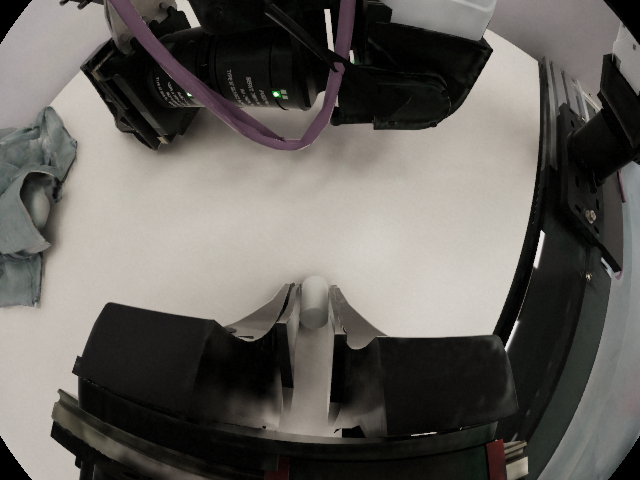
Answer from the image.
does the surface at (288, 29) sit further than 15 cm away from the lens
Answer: No.
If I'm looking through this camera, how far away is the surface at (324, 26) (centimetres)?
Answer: 9.2 cm.
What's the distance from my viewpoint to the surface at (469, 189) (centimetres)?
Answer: 17.3 cm.
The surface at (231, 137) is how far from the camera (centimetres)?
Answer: 18.7 cm.
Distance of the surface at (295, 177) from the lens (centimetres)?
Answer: 17.5 cm.
